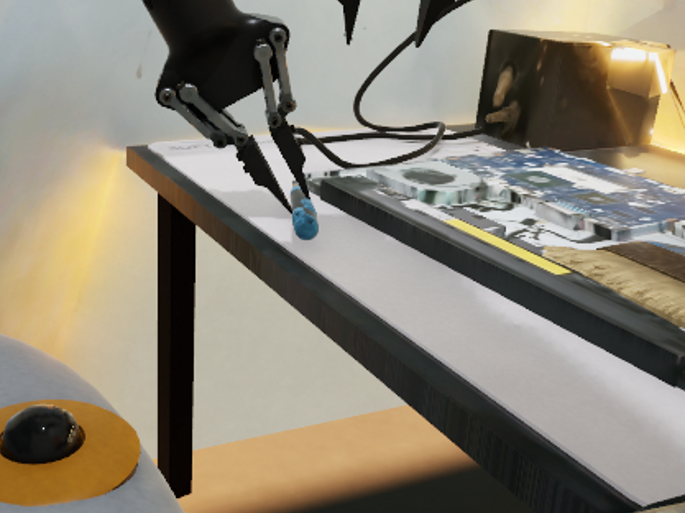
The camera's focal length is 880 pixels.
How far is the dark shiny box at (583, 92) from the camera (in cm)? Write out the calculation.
Actual span ≈ 16.6 cm
Edge pixels: (481, 83), (660, 99)
Span in the image = √((660 − 481)² + (99 − 83)²) = 180 px
Distance = focal length × actual span ÷ span in the image = 880 × 16.6 ÷ 180 = 81.2 cm
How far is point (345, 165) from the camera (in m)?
0.710
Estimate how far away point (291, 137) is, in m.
0.564
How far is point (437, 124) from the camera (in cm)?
83.3
